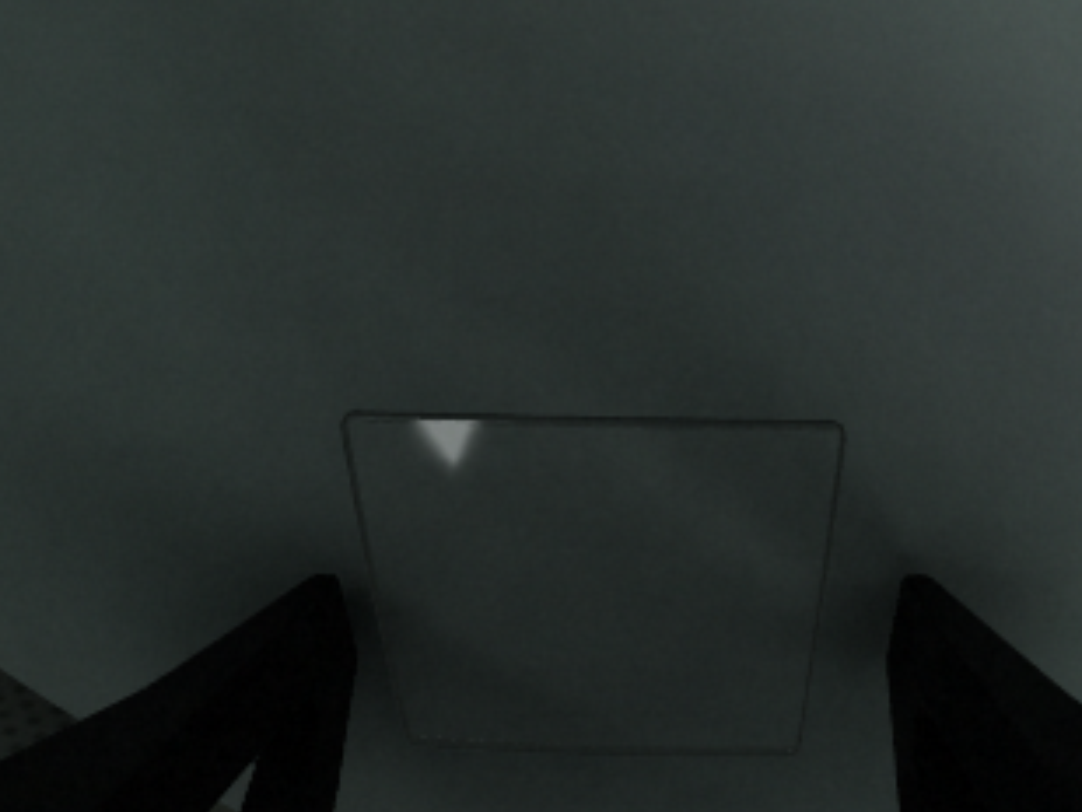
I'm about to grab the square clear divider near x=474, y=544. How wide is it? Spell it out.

Two inches

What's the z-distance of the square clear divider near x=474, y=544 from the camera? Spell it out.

Four inches

